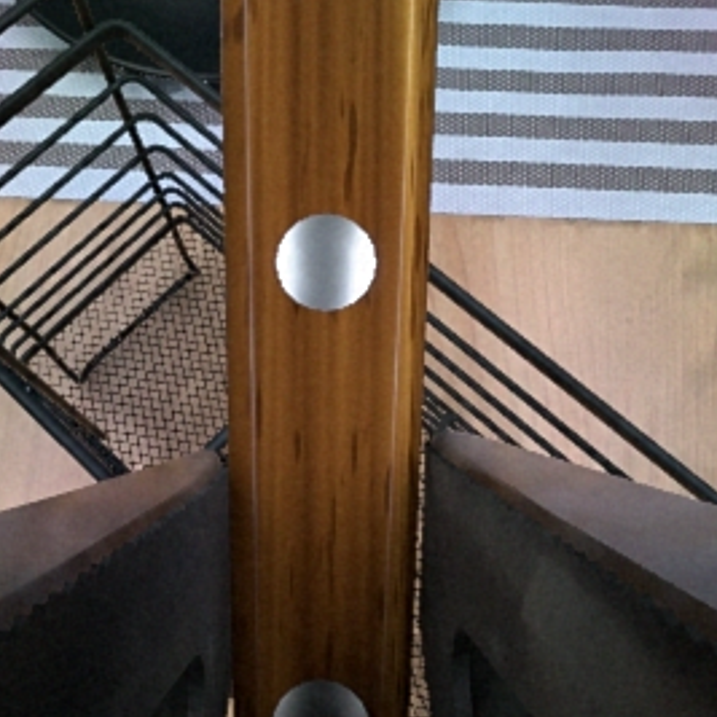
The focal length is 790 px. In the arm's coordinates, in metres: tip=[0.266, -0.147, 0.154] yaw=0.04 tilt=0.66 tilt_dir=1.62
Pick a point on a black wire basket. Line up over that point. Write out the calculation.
Black wire basket: pixel (6, 377)
Going straight down, the gripper lands at: (335, 574)
Error right in the image ≈ -0.060 m
Error up in the image ≈ 0.031 m
Image right, in the arm's axes = (cos(yaw), sin(yaw)) = (cos(0.04), sin(0.04)) = (0.999, 0.040)
Image up, in the arm's axes = (-sin(yaw), cos(yaw)) = (-0.040, 0.999)
Move = error right · image right + error up · image up = -0.060 · (0.999, 0.040) + 0.031 · (-0.040, 0.999) = (-0.061, 0.029) m
Goal = tip + move = (0.266, -0.147) + (-0.061, 0.029) = (0.205, -0.118) m
Distance to move = √((-0.061)² + 0.029²) = 0.068 m
Lined up before the move (within 0.02 m)? 0.068 ≥ 0.02, so no
